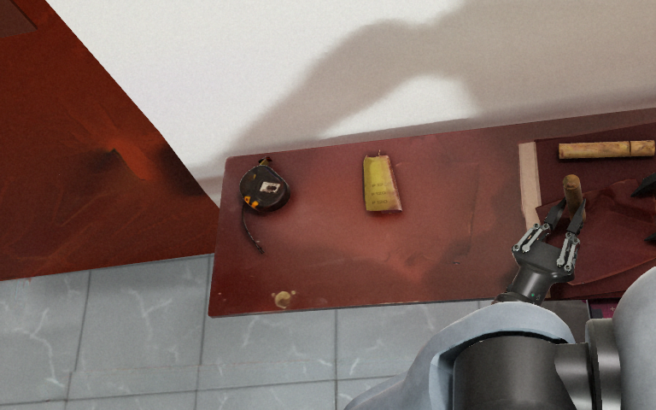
Looking at this photo, what's the depth of the light wooden dowel near (638, 145)?
1. 4.2 ft
2. 2.8 ft
1.
Can you tell how much farther the camera is from the spot at (281, 327) than from the curled yellow sandpaper near (375, 178)?
1. 9.8 ft
2. 2.3 ft
3. 20.4 ft
4. 4.7 ft
2.
depth of the spot at (54, 167)
1. 5.8 ft
2. 4.1 ft
3. 2.9 ft
1.
Camera-to-spot at (40, 131) range?
1. 3.7 ft
2. 5.3 ft
2.
I need to know if the spot at (524, 295) is closer than 6.8 ft to the camera.
1. No
2. Yes
2.
Compute the depth of the spot at (330, 328) in camera coordinates.
1. 4.4 ft
2. 1.9 ft
3. 2.9 ft
4. 6.7 ft
4.
